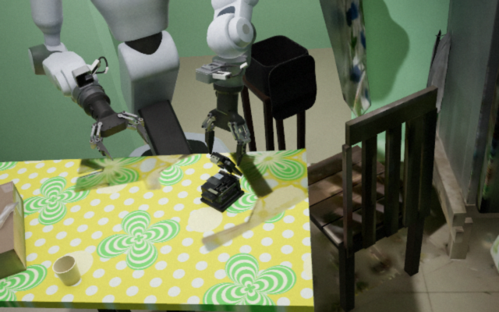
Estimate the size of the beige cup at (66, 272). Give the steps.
Physical size ≈ 6.7 cm
Edge pixels: (61, 256), (71, 286)
Size in the image = √((71 - 61)² + (286 - 256)²) = 32 px
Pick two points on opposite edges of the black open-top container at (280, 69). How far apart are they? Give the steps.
Physical size ≈ 27.9 cm
Edge pixels: (260, 41), (308, 109)
Size in the image = √((308 - 260)² + (109 - 41)²) = 83 px
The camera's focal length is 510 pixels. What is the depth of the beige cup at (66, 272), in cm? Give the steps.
Distance = focal length · physical size / size in the image = 510 · 6.7 / 32 = 106.8 cm
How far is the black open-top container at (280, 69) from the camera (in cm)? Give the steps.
Distance = focal length · physical size / size in the image = 510 · 27.9 / 83 = 171.4 cm
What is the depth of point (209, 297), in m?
1.04
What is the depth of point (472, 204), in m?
1.73
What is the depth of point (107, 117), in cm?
123.5
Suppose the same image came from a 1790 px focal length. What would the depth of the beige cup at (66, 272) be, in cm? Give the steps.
Distance = focal length · physical size / size in the image = 1790 · 6.7 / 32 = 374.8 cm
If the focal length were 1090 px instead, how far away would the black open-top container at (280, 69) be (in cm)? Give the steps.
Distance = focal length · physical size / size in the image = 1090 · 27.9 / 83 = 366.4 cm
